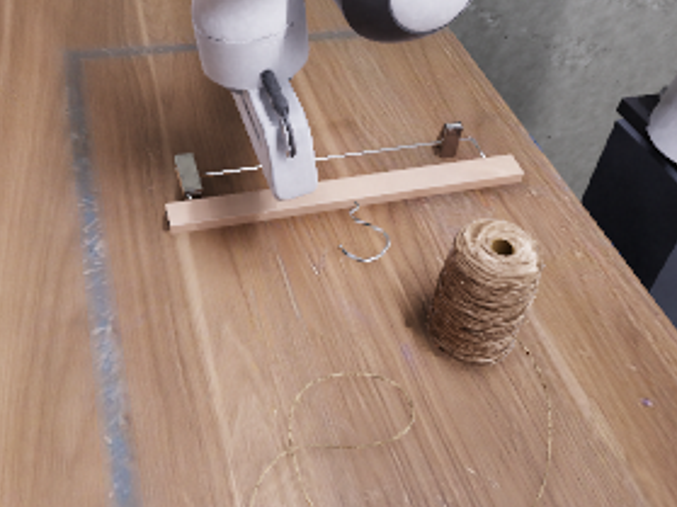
The light brown bar at pixel (462, 178) and the point at (83, 3) are 55.1 centimeters apart.
The point at (13, 408) has a depth from the camera of 58.7 centimeters.
Measured from the camera, the point at (365, 209) is 79.1 centimeters away.
Judging by eye, the point at (619, 66) is 151.0 centimeters from the camera.
Between the point at (83, 3) and the point at (188, 302), the one that lies farther from the camera is the point at (83, 3).
From the viewpoint of this photo, the light brown bar at pixel (462, 178) is 81.2 centimeters away.
Subtracting the depth of the point at (137, 202) from that of the point at (583, 78) gives 75.1 centimeters.
